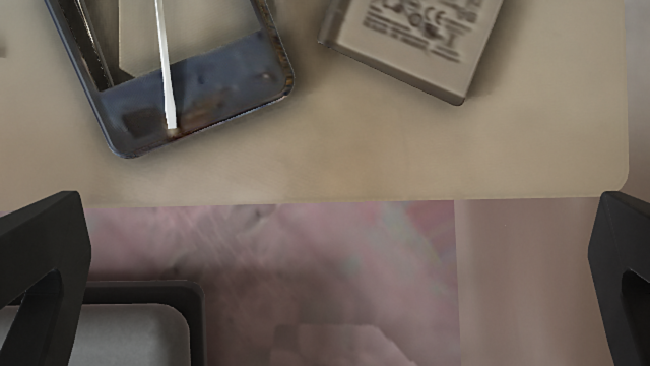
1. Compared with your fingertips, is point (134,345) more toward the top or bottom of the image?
Point (134,345) is nearer the bottom of the image than the fingertips.
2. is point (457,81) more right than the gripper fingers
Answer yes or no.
yes
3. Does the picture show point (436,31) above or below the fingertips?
In the picture, point (436,31) is above the fingertips.
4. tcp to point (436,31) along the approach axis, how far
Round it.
Still 15 centimetres.
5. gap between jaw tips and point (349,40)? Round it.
Around 16 centimetres to point (349,40).
